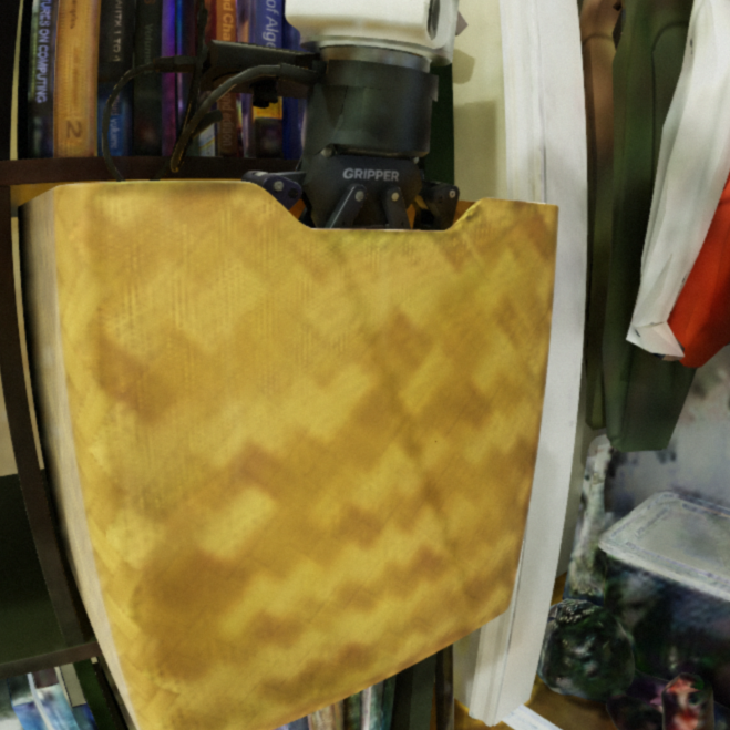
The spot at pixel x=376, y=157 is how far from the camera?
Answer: 30.2 cm
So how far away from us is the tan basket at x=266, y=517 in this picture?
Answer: 26.5 cm
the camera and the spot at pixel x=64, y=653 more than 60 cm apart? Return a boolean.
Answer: False
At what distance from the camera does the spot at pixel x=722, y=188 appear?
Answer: 65.0 cm
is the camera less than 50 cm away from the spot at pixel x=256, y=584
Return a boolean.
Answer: True
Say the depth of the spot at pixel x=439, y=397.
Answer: 31.5 cm
